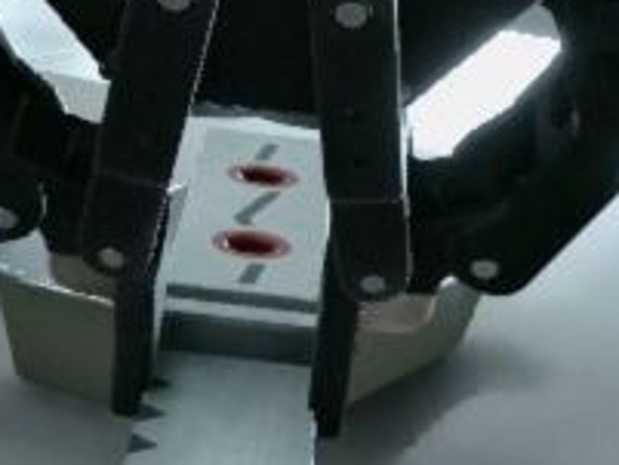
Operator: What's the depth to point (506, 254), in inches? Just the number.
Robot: 11.9
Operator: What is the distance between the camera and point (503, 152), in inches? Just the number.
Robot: 12.5
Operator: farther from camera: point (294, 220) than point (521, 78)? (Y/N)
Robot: N
